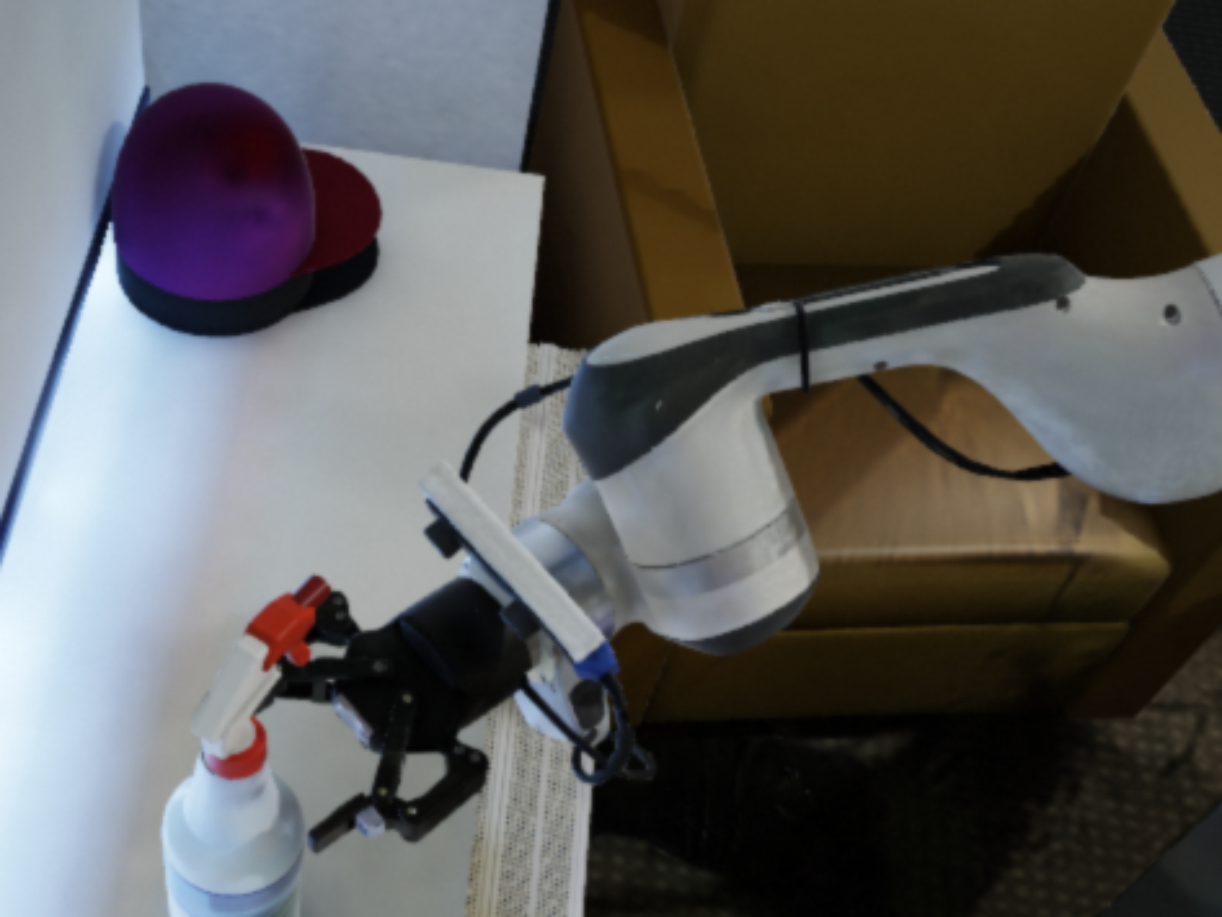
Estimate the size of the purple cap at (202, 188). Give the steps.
Real span ≈ 18.4 cm
Edge pixels: (127, 133), (314, 270)
Span in the image = √((314 - 127)² + (270 - 133)²) = 232 px
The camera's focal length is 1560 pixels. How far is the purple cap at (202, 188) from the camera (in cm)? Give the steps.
Distance from the camera = focal length × real span / span in the image = 1560 × 18.4 / 232 = 123.7 cm
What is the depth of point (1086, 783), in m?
2.070
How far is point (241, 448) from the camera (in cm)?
125.2
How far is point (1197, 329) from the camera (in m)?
0.721
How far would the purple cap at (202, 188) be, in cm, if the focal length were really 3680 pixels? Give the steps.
Distance from the camera = focal length × real span / span in the image = 3680 × 18.4 / 232 = 291.9 cm
